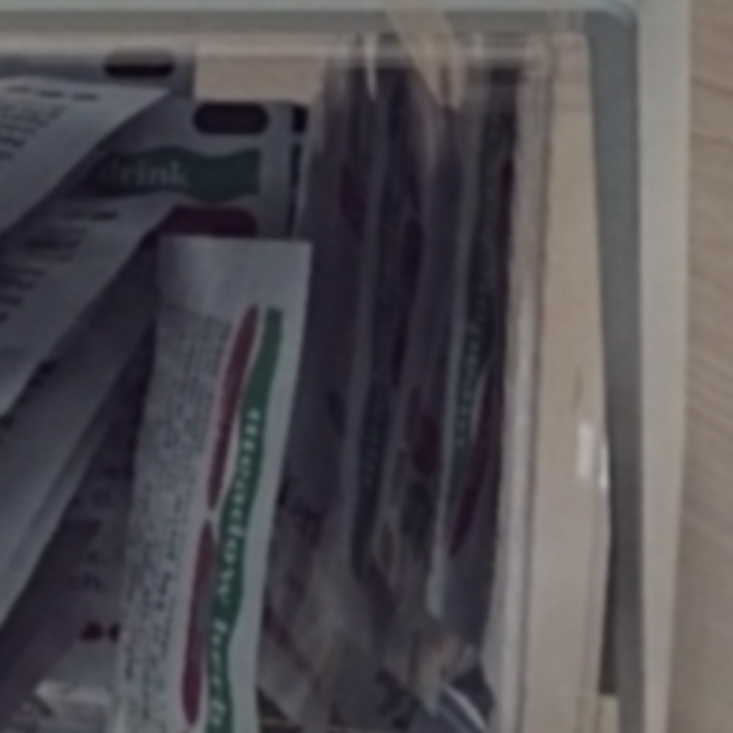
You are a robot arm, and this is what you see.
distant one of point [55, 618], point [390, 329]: Point [55, 618].
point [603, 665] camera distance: 20 cm.
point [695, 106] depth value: 37 cm.
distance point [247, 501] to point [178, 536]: 2 cm.
